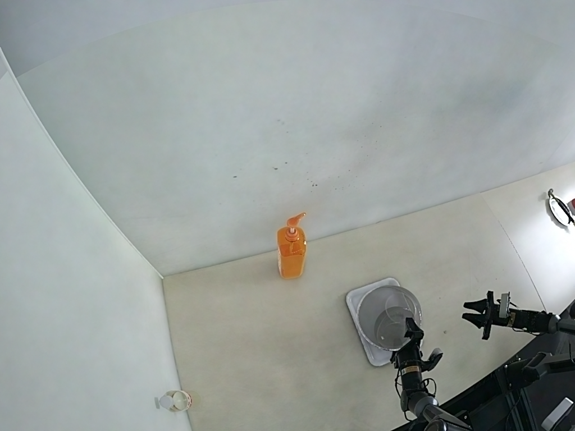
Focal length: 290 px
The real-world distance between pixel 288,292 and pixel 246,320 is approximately 16.2cm.
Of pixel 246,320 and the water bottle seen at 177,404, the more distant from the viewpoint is pixel 246,320.
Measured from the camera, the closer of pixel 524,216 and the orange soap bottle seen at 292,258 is the orange soap bottle seen at 292,258.
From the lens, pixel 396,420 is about 67.2cm away.
